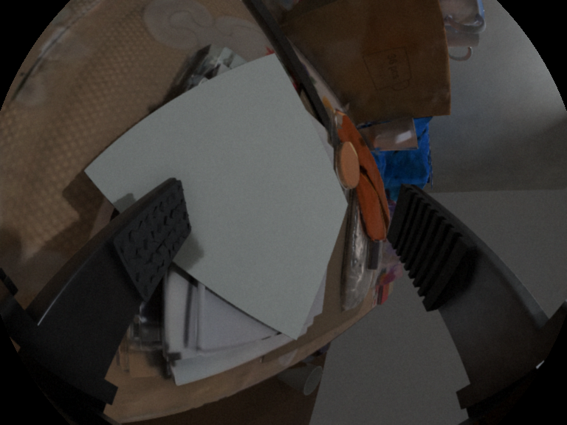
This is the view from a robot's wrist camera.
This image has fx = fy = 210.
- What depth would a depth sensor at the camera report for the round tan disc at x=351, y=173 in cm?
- approx. 37.0 cm
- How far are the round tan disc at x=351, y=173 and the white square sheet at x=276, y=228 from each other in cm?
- approx. 26.3 cm
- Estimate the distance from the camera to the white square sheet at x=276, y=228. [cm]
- approx. 16.1 cm
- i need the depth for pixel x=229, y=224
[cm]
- approx. 12.6 cm
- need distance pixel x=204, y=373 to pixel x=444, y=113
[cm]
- approx. 63.0 cm
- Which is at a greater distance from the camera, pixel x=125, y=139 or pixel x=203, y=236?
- pixel x=203, y=236
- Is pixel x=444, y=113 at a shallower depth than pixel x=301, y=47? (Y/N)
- N
